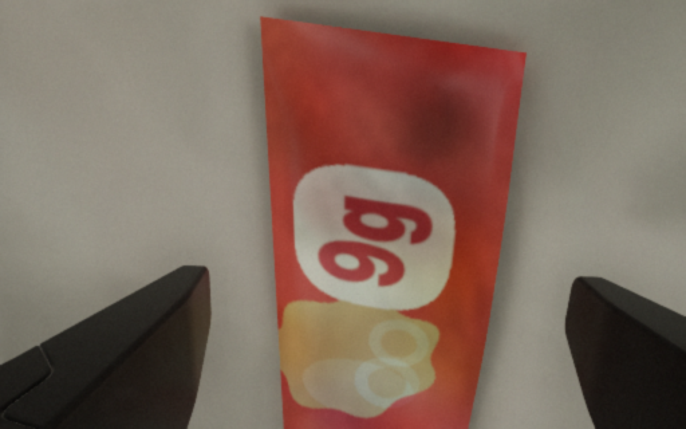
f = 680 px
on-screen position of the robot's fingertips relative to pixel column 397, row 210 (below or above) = below
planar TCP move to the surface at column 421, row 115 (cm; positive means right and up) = [+1, +3]
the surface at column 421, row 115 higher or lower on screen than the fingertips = higher
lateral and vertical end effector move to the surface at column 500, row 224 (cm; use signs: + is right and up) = [+2, +1]
